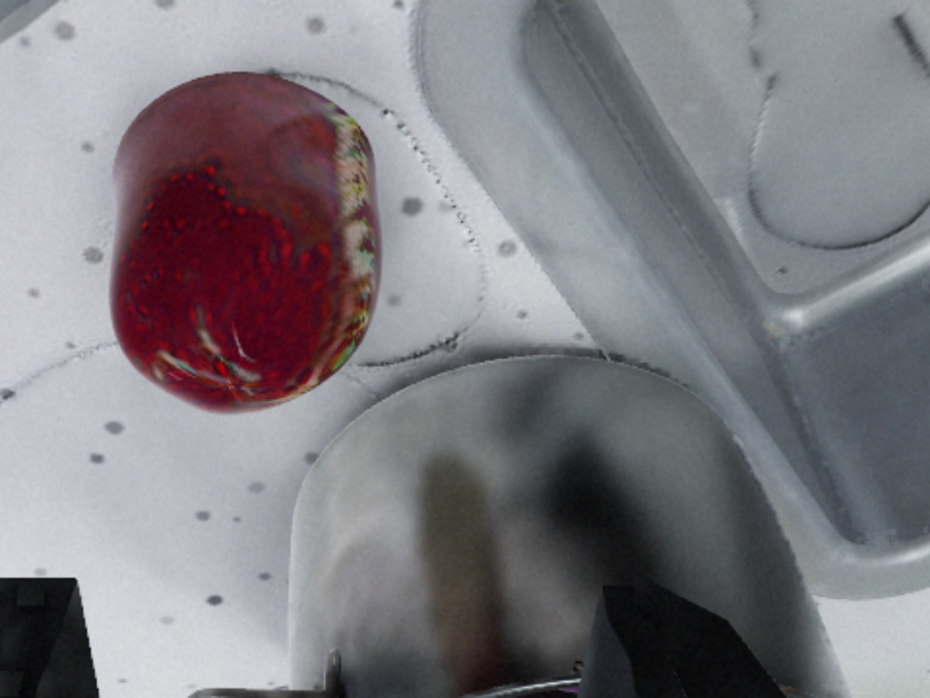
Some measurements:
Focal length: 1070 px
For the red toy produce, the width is 0.04 meters.
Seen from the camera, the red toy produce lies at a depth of 0.14 meters.
